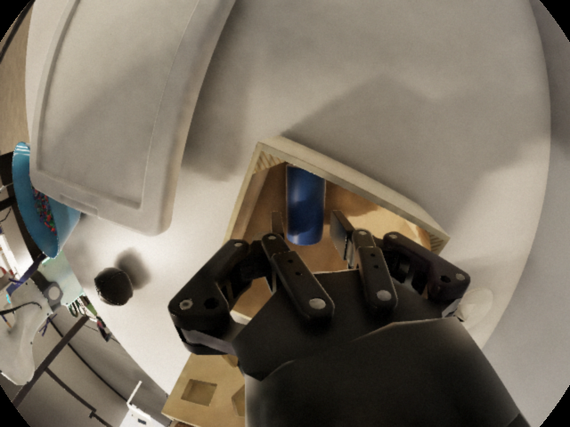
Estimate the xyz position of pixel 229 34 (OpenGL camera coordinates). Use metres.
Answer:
(-0.045, 0.146, -0.142)

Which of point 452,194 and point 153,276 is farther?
point 153,276

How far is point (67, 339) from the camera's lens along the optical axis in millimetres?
484

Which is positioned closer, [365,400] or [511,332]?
[365,400]

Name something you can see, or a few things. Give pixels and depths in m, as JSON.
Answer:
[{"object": "rectangular plastic lid", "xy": [141, 92], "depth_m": 0.132}]

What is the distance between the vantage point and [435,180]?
163mm

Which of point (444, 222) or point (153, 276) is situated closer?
point (444, 222)

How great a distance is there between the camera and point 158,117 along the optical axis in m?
0.135

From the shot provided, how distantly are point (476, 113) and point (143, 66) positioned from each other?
27.0cm

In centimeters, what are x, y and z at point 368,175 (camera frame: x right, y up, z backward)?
(6.6, 3.0, -17.3)

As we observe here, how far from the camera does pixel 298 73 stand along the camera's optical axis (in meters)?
0.150

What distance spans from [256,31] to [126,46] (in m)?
0.107

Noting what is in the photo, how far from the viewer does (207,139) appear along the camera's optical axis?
0.180 meters

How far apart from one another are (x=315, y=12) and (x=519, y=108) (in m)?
0.207

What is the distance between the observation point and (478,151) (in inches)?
5.72

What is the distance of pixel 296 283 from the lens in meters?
0.083

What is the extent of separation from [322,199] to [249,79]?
109 mm

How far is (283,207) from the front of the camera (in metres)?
0.190
